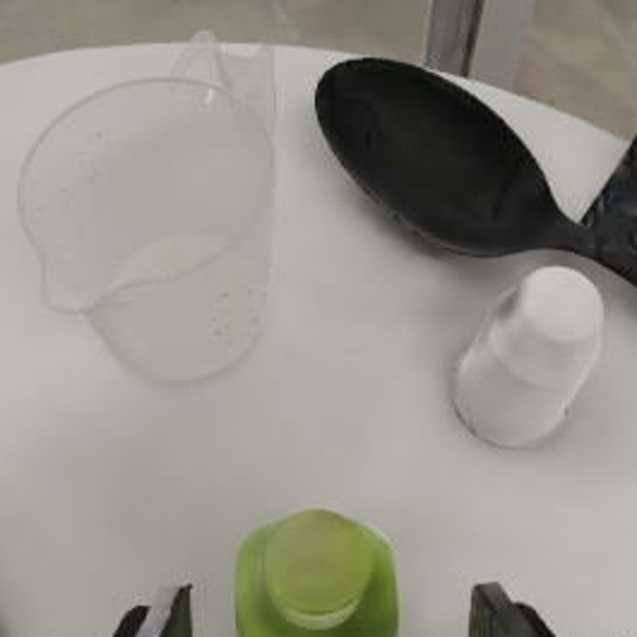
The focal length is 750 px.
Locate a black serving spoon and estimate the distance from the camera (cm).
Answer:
(419,179), 32.3 cm

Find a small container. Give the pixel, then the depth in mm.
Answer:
(551, 311), 218 mm

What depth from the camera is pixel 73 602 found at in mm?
242

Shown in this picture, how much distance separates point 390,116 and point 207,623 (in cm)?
21.8

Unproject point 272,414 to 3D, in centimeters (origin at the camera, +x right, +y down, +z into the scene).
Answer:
(-1.7, 3.6, 27.7)

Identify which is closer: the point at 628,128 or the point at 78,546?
the point at 78,546

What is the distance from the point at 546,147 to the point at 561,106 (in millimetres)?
1111

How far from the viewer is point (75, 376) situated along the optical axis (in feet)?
0.929

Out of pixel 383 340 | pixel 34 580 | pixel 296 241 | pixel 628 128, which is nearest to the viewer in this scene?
pixel 34 580

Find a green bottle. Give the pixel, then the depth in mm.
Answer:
[344, 628], 159 mm

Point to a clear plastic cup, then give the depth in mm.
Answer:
(162,263), 306 mm

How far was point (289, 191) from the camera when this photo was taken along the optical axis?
327 mm

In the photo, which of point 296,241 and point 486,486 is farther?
point 296,241

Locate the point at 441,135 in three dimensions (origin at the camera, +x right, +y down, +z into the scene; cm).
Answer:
(5.4, -8.0, 32.2)

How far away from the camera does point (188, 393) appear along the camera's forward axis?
0.281 metres

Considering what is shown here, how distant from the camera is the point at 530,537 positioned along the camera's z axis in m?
0.255

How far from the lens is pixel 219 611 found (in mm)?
242

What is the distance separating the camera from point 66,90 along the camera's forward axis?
35.8cm

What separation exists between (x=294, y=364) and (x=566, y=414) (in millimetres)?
107

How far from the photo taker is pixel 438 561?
0.826 ft

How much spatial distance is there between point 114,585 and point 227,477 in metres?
0.057
